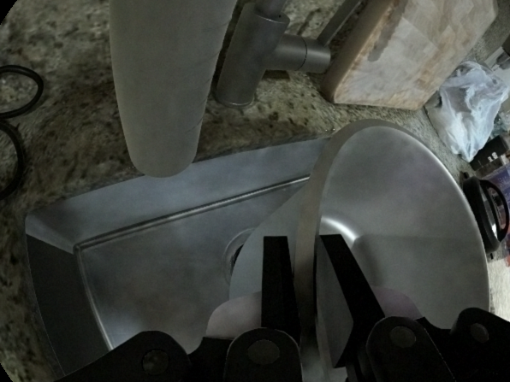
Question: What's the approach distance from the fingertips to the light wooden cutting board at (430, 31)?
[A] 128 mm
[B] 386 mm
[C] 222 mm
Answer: [C]

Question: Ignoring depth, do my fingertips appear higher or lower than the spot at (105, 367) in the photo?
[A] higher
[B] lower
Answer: [A]

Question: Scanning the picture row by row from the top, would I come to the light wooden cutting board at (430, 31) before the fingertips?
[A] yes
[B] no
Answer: [A]

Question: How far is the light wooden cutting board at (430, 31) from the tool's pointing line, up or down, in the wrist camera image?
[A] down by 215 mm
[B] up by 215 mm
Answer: [B]

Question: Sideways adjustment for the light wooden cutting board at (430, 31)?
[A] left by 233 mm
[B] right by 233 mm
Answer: [B]

